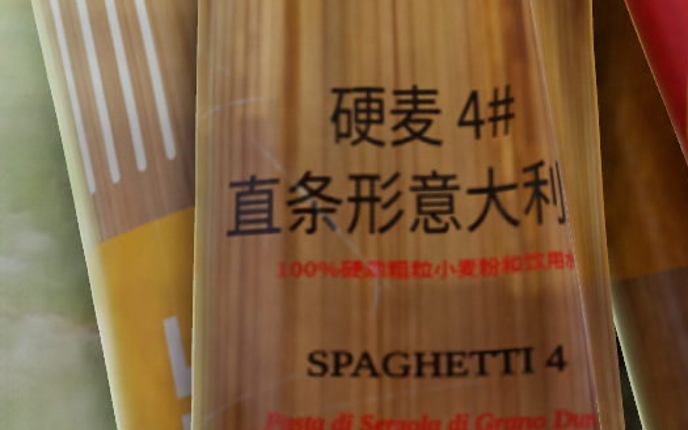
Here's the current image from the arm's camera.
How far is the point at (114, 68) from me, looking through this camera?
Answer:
13.6 centimetres
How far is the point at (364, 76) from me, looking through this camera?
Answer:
11.1 centimetres
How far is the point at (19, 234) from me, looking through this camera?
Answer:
15.9 centimetres
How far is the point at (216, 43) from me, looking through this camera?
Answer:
11.8 centimetres
